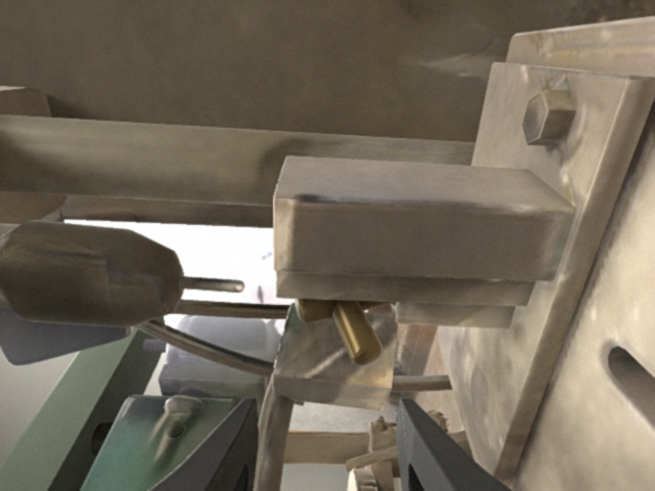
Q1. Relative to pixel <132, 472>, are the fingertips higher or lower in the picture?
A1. higher

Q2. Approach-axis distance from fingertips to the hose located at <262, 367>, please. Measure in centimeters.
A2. 15.9 cm

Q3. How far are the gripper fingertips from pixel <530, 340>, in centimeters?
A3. 7.0 cm

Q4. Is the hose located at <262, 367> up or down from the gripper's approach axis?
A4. down

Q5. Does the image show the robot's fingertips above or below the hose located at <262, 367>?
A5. below

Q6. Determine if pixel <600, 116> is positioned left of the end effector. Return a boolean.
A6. false

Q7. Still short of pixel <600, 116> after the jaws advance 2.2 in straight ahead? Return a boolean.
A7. false

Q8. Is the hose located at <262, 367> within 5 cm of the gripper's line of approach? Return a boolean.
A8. false

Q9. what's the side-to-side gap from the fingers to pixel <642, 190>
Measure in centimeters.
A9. 7.8 cm to the right

